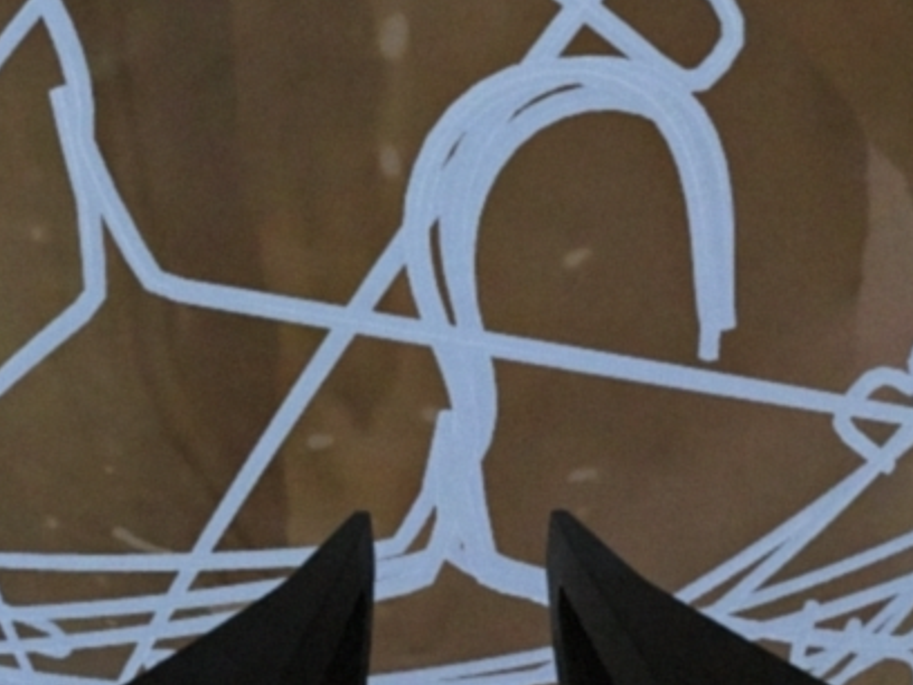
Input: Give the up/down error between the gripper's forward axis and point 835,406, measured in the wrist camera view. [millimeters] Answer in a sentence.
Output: In gripper coordinates, the vertical delta from the gripper's pointing axis to point 835,406 is 19 millimetres up.
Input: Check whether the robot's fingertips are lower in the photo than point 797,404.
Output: Yes.
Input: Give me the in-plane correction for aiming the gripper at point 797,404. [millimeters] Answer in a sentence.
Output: To center point 797,404 on the tool axis, the gripper moves 71 millimetres right and 20 millimetres up.
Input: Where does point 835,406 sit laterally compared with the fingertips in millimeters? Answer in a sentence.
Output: Laterally, point 835,406 lies away from the gripper tips by 82 millimetres right.
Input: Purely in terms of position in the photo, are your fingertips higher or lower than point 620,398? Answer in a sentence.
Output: In the photo, the fingertips appear lower than point 620,398.
